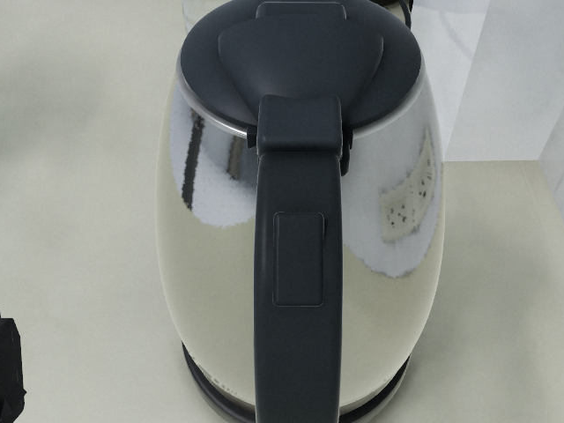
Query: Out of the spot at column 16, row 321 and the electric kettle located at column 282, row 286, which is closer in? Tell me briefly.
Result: The electric kettle located at column 282, row 286.
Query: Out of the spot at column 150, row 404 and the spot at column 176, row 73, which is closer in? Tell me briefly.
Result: The spot at column 176, row 73.
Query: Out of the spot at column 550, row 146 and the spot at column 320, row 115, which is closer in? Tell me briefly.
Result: The spot at column 320, row 115.
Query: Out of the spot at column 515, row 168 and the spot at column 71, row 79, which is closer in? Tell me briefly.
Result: The spot at column 515, row 168.
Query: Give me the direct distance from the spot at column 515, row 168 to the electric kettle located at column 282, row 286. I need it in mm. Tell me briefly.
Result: Roughly 392 millimetres.
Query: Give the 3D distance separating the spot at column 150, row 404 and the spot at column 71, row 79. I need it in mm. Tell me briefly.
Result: Straight line: 361 millimetres.
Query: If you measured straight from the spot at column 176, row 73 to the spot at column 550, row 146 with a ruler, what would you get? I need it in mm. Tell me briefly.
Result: roughly 366 millimetres
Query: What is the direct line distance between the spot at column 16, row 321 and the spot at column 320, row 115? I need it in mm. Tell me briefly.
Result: Best guess: 316 millimetres.
